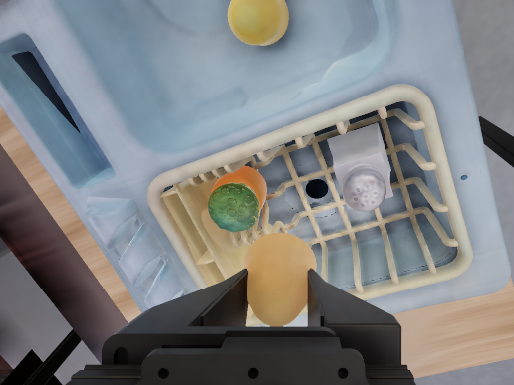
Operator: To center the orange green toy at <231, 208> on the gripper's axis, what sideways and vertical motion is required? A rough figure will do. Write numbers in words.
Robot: three centimetres to the left, three centimetres up
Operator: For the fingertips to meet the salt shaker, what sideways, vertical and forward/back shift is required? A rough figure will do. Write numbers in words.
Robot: five centimetres to the right, five centimetres up, three centimetres forward
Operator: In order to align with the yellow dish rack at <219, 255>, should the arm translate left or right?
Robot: left
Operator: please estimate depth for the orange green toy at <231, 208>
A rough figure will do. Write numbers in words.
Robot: twenty-three centimetres
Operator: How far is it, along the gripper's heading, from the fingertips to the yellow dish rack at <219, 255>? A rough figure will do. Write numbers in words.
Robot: eight centimetres
